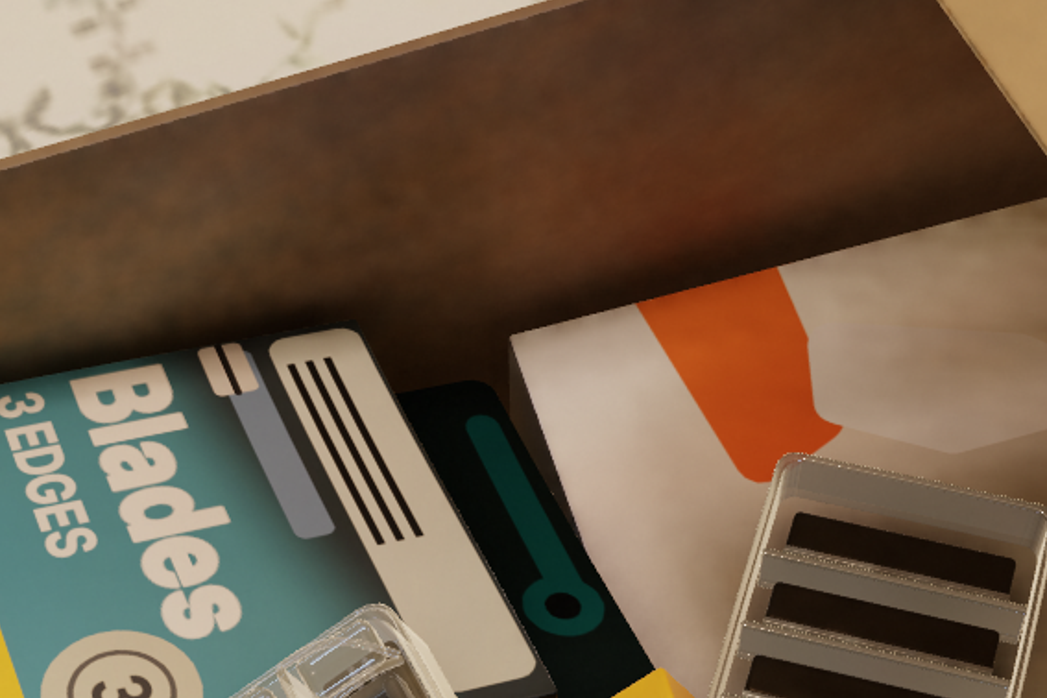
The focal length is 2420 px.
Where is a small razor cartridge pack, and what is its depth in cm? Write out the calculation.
Pixel: (846, 634)
Edge pixels: (733, 606), (1026, 672)
Apparent size = √((1026 − 733)² + (672 − 606)²) = 300 px
Physical size ≈ 4.3 cm
Depth = focal length × physical size ÷ apparent size = 2420 × 4.3 ÷ 300 = 34.7 cm
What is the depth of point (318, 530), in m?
0.35
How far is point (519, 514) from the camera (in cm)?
37.5
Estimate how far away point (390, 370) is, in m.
0.40
